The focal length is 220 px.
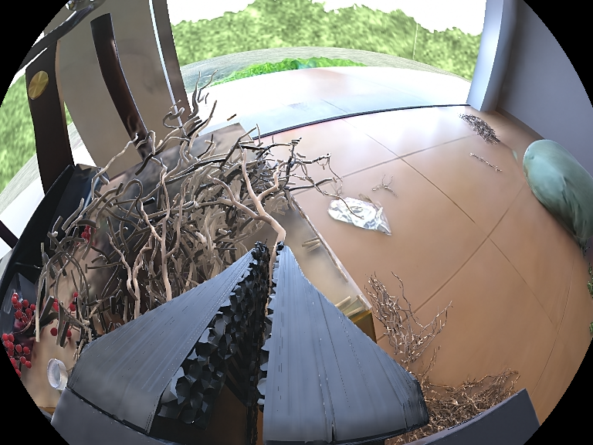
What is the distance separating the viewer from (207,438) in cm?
2.3

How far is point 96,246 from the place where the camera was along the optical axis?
208 millimetres

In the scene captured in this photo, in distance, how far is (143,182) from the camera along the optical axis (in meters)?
0.28

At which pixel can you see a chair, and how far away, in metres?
(62, 148), 0.246 metres

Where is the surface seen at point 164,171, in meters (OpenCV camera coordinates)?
(-0.133, -0.051, 0.188)

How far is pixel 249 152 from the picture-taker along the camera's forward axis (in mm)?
301

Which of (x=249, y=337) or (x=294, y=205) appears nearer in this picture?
(x=249, y=337)

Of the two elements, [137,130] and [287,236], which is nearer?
[287,236]

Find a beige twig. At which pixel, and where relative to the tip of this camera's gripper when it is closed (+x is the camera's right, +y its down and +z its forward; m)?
[269, 220], offset (-0.002, -0.016, 0.008)

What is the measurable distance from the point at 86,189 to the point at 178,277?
1.015 feet

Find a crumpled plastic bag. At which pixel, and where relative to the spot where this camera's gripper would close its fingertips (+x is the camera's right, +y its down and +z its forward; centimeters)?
(367,209), offset (26.9, -6.1, 67.2)

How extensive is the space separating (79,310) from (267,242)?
0.581ft

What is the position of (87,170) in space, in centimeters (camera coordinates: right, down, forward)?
(-40.8, -10.2, 28.0)

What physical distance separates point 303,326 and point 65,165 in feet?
1.78

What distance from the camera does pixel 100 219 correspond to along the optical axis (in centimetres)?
23.8

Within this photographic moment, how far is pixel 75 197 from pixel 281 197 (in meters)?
0.37

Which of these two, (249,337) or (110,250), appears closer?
(249,337)

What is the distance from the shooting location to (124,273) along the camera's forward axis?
186 millimetres

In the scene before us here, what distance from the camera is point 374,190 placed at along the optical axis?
878 mm

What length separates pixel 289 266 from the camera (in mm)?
64
